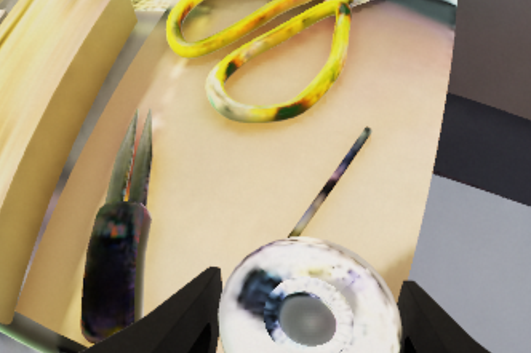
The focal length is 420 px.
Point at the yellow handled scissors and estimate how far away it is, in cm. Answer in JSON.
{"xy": [344, 2], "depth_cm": 20.7}
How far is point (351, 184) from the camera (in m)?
0.180
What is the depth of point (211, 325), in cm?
9.8
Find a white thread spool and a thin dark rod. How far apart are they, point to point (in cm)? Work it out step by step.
White thread spool: pixel (293, 334), depth: about 9.5 cm
Thin dark rod: pixel (306, 219), depth: about 16.9 cm
Offset across the image: about 2.6 cm
Depth offset = 16.9 - 9.5 = 7.4 cm
Straight-line distance = sqrt(offset across the image^2 + depth offset^2) = sqrt(2.6^2 + 7.4^2) = 7.8 cm
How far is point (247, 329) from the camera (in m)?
0.087
